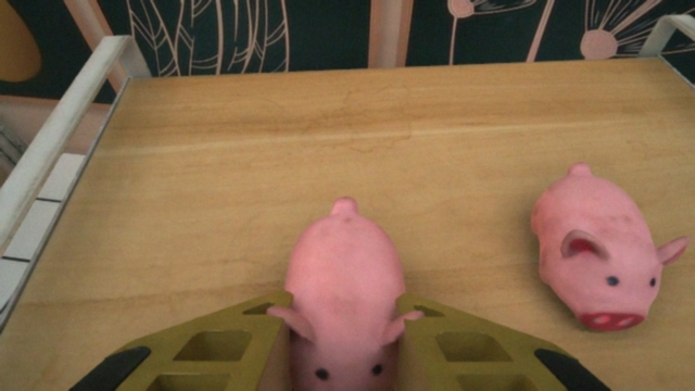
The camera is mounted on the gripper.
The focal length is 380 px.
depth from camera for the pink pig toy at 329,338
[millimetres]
About 75 mm
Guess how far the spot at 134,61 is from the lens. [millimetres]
About 192 mm
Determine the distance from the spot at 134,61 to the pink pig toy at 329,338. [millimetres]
About 185 mm
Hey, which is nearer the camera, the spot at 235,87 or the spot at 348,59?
The spot at 235,87
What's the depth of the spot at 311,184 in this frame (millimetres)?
About 152 mm
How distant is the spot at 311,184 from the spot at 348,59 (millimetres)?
About 324 mm
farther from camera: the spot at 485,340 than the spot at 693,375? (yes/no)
No
